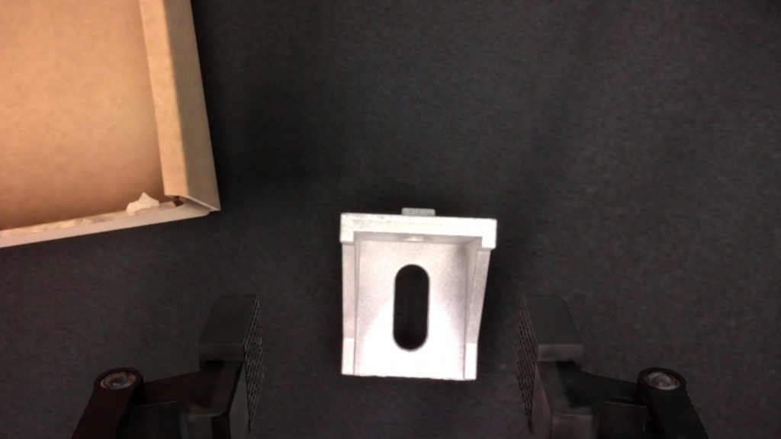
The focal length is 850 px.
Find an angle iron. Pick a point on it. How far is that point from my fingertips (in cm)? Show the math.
Where the fingertips would meet: pixel (389, 347), depth ~ 15.7 cm
Angle iron: pixel (393, 243), depth ~ 22.4 cm
Forward = object depth - fingertip depth = 22.4 - 15.7 = 6.7 cm
Right of the fingertips ~ 0.1 cm
Down from the fingertips ~ -1.7 cm
Straight-line distance = sqrt(forward**2 + right**2 + down**2) = sqrt(6.7**2 + 0.1**2 + (-1.7)**2) = 6.9 cm
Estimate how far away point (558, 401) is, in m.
0.13
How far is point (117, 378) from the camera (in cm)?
13.1
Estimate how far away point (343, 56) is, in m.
0.23
